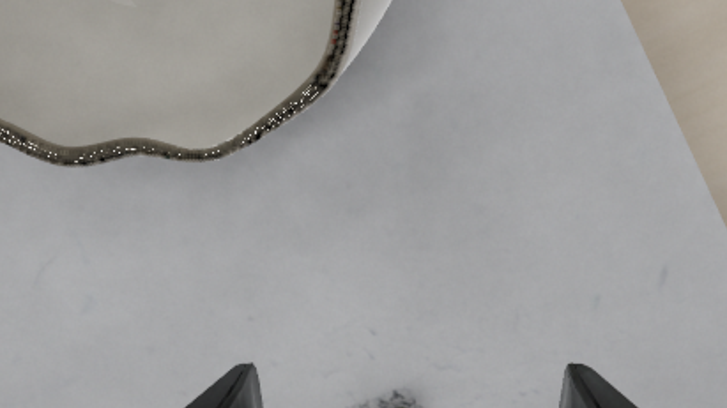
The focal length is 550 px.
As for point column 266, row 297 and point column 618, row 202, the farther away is point column 266, row 297.
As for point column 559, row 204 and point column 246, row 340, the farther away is point column 246, row 340.
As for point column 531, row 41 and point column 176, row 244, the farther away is point column 176, row 244.
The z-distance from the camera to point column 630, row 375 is 18.9 centimeters.
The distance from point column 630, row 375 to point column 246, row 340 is 14.0 centimeters.
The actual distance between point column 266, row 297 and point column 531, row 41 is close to 12.6 centimeters.
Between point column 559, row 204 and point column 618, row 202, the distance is 1.8 centimeters.
